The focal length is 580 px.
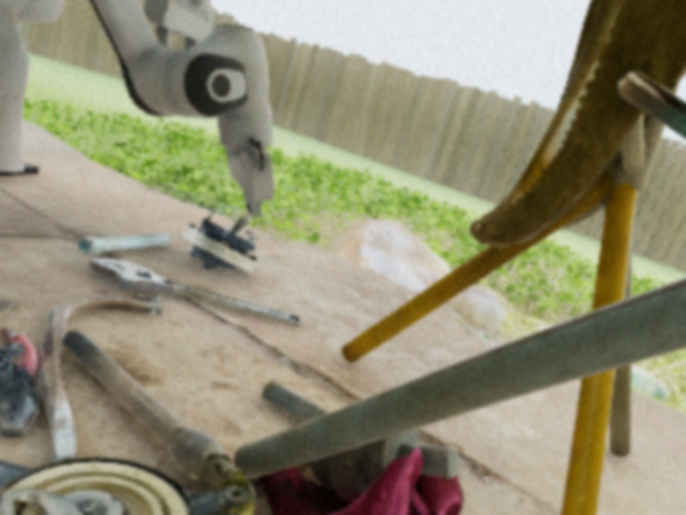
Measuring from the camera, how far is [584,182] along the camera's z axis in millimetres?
515

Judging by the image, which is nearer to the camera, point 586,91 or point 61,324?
point 586,91

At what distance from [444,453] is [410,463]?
0.036 meters

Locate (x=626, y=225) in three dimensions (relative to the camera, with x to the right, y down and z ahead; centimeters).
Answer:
(27.4, -3.1, 54.5)

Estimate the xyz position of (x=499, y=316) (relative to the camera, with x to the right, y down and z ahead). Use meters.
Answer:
(0.461, 0.174, 1.664)

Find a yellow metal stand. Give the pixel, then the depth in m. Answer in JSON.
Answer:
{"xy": [614, 261], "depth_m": 0.528}

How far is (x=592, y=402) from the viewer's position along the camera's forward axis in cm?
47.0

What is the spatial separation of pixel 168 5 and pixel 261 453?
32.42 inches

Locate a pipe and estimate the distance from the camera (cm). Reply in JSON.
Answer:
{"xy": [190, 455], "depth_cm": 44.8}

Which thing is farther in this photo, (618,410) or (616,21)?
(618,410)

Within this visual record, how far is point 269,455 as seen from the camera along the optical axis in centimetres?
43.8

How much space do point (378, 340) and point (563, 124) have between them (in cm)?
35.5

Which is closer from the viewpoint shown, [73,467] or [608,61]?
[73,467]

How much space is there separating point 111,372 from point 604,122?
49.7 centimetres

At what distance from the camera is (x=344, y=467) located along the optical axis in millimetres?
444

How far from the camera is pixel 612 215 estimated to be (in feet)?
1.823

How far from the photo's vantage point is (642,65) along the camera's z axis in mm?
498

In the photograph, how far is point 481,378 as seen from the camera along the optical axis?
29.7cm

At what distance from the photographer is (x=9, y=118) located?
3.842ft
